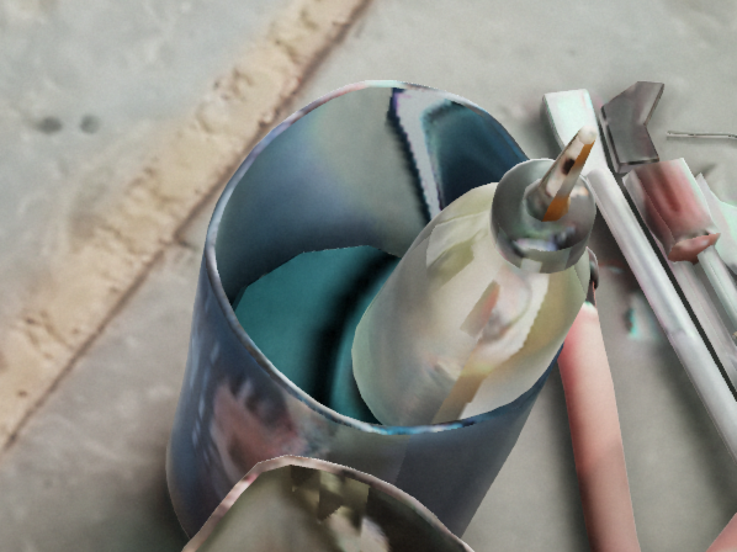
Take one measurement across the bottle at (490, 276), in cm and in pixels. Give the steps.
True size: about 4.6 cm
Edge pixels: (422, 229), (567, 331)
Apparent size = sqrt((567 - 422)^2 + (331 - 229)^2) = 177 px
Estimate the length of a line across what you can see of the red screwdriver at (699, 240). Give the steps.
True size: about 1.9 cm
Edge pixels: (668, 258), (719, 230)
Apparent size = sqrt((719 - 668)^2 + (258 - 230)^2) = 58 px
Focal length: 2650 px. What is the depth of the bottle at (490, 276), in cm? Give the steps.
Distance = focal length * true size / apparent size = 2650 * 4.6 / 177 = 68.9 cm
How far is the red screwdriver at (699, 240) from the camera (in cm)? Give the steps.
Distance = focal length * true size / apparent size = 2650 * 1.9 / 58 = 86.8 cm
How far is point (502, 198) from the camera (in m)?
0.64
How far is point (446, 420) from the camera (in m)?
0.71
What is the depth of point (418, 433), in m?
0.70
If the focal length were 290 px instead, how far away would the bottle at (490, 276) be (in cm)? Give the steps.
Distance = focal length * true size / apparent size = 290 * 4.6 / 177 = 7.5 cm
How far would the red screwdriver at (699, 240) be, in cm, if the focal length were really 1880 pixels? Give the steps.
Distance = focal length * true size / apparent size = 1880 * 1.9 / 58 = 61.6 cm
